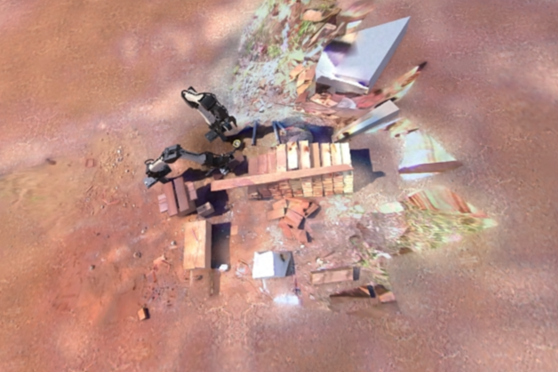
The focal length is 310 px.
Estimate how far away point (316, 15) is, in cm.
287.5
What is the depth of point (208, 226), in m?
2.16
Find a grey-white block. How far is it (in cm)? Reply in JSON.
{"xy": [364, 61], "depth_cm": 240.3}
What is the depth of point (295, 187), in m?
2.15
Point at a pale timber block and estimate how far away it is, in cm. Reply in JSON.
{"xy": [196, 260], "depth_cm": 201.3}
